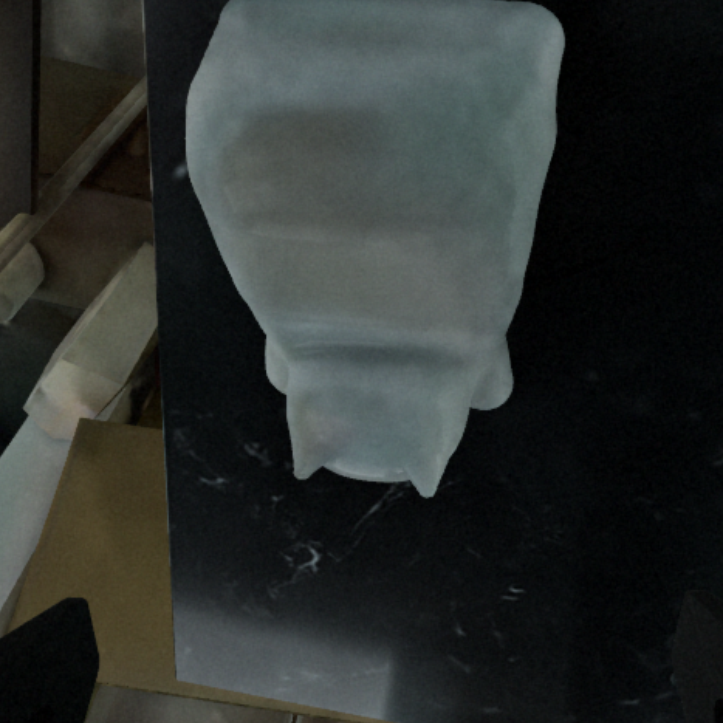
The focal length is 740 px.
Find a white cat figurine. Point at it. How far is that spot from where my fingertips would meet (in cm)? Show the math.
Where the fingertips would meet: pixel (383, 625), depth ≈ 11.2 cm
White cat figurine: pixel (398, 257), depth ≈ 17.0 cm
Ahead = object depth − fingertip depth = 17.0 − 11.2 = 5.8 cm
Right of the fingertips ≈ 0.3 cm
Down from the fingertips ≈ -6.4 cm
Straight-line distance = √(ahead² + right² + down²) = √(5.8² + 0.3² + (-6.4)²) = 8.6 cm
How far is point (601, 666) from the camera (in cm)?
42.3
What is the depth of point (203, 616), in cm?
43.8
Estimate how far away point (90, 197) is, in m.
0.904
